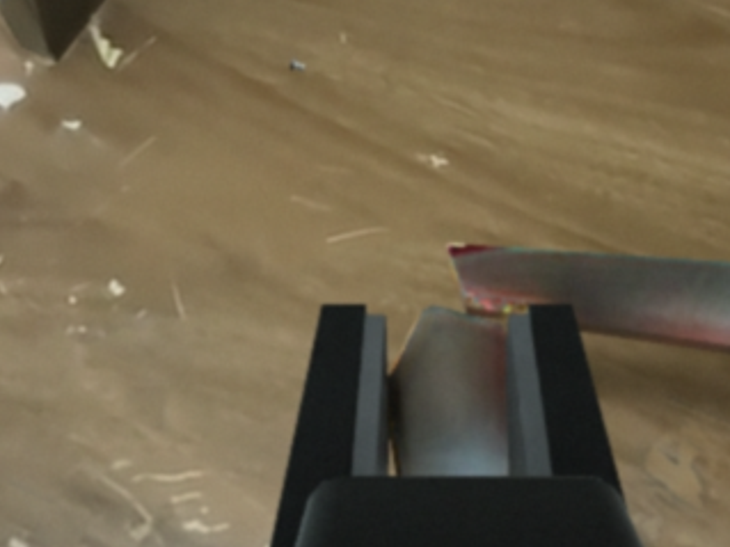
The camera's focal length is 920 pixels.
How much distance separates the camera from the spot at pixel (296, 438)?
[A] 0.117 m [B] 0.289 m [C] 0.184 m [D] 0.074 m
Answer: A
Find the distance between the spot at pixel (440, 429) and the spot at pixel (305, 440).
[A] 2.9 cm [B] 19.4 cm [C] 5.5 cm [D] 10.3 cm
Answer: A
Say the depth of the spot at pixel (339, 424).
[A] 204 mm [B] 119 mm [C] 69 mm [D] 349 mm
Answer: B
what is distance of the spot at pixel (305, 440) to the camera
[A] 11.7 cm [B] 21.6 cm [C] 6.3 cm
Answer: A
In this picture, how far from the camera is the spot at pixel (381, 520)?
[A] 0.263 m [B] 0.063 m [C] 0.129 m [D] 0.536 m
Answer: B
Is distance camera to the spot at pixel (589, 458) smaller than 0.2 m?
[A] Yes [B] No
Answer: A
